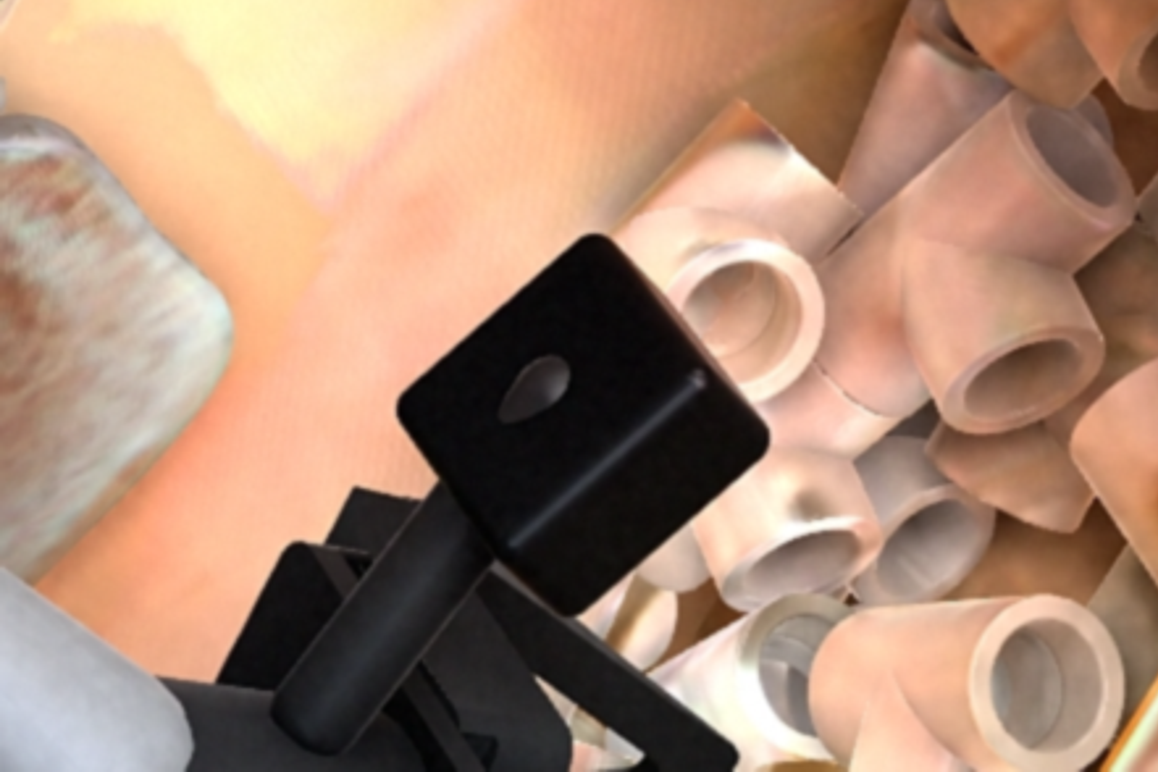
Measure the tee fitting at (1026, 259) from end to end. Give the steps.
Actual size ≈ 6.7 cm
Opposite edges: (862, 406), (1125, 171)
Size in the image = √((1125 − 862)² + (406 − 171)²) = 353 px
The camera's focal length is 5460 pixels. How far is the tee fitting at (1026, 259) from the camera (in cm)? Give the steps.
Distance = focal length × actual size ÷ size in the image = 5460 × 6.7 ÷ 353 = 103.6 cm
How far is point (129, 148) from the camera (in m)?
0.967
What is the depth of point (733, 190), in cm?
102.9
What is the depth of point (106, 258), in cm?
96.5
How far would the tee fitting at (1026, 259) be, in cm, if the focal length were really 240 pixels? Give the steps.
Distance = focal length × actual size ÷ size in the image = 240 × 6.7 ÷ 353 = 4.6 cm
